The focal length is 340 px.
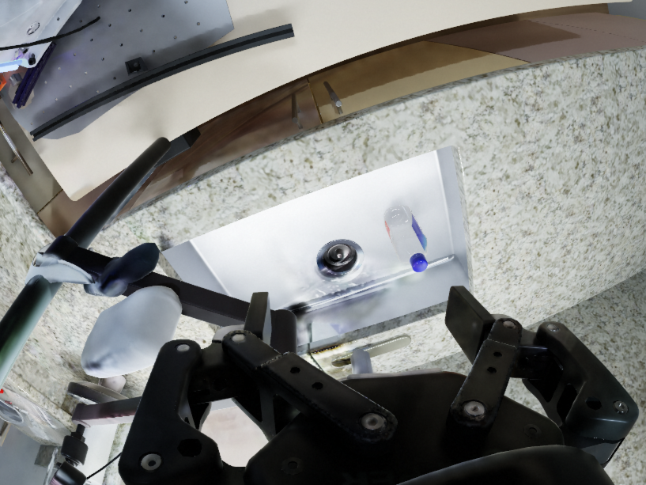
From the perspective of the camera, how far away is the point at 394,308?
2.650 feet

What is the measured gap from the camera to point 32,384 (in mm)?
720

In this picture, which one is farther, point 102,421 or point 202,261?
point 202,261

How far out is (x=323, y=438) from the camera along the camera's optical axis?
0.073 m

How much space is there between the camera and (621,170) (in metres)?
0.539

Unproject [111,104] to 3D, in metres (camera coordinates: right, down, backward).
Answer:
(-0.336, -0.228, -0.454)

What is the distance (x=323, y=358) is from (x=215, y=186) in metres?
0.483

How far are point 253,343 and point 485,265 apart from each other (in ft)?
2.143

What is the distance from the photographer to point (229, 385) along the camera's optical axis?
0.106 m

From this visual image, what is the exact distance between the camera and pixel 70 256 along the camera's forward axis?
25.5 cm

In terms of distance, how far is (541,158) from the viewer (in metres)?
0.522

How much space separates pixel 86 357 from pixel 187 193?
33.7cm

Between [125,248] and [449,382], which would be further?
[125,248]

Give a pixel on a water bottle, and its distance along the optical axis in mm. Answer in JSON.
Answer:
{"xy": [407, 244], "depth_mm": 645}

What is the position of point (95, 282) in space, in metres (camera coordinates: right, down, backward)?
(-0.205, 0.034, -0.263)

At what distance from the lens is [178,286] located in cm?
29.8

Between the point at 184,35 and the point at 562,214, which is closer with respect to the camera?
the point at 184,35

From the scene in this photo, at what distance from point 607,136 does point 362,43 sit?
50.9cm
